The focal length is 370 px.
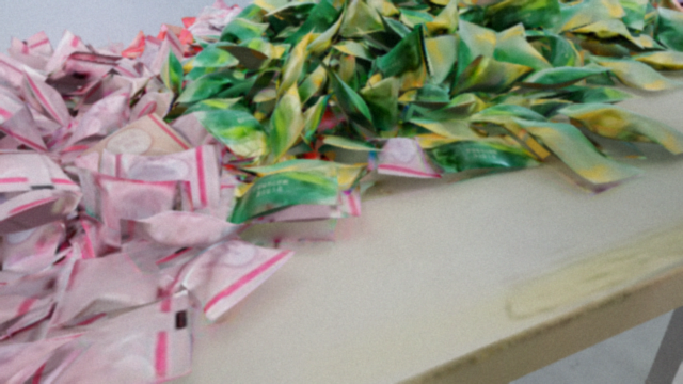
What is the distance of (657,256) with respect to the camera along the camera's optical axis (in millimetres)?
153

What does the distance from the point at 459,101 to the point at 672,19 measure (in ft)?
0.972

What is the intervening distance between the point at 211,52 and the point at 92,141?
12.2 centimetres

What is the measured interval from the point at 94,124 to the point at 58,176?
0.049 meters

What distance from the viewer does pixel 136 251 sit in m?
0.186

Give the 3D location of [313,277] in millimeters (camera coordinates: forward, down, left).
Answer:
(176, 41, 14)

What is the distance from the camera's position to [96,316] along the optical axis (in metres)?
0.173

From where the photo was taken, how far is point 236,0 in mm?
708

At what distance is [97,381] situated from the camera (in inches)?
5.14

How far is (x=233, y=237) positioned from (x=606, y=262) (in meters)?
0.169

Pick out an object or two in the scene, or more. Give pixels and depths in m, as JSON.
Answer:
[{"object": "green candy", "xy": [625, 125], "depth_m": 0.220}, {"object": "pale pink candy", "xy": [399, 152], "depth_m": 0.238}]

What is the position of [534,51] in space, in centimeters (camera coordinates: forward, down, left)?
(33.7, -12.9, -17.7)

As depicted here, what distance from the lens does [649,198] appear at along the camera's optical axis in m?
0.187

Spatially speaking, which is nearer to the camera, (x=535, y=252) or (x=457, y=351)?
(x=457, y=351)

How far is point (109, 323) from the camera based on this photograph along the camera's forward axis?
0.150m

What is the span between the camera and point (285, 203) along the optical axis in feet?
0.616

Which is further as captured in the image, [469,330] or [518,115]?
[518,115]

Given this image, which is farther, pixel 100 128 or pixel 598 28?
pixel 598 28
